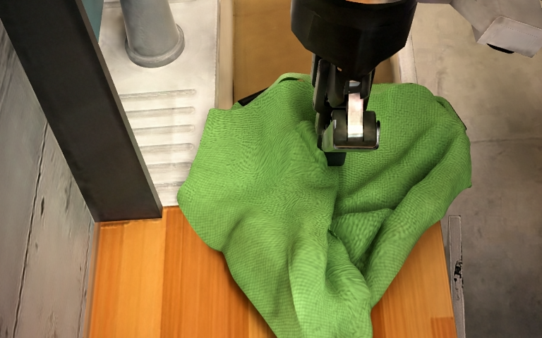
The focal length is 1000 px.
Along the viewing direction, how far away is point 21,334 (inches)? Return JSON.
=> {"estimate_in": 22.2}
Calculate the distance from point 21,334 to point 79,17. Answer in inches. Return JSON.
=> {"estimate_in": 7.2}
distance from point 186,299 to point 490,91 (inches)? Return JSON.
=> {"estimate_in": 37.0}
Find which of point 79,17 and point 94,152 lies farther from the camera. Return JSON.
=> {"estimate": "point 94,152"}
What's the distance from my viewpoint to point 451,223 (inches)? Return JSON.
=> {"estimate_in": 28.6}
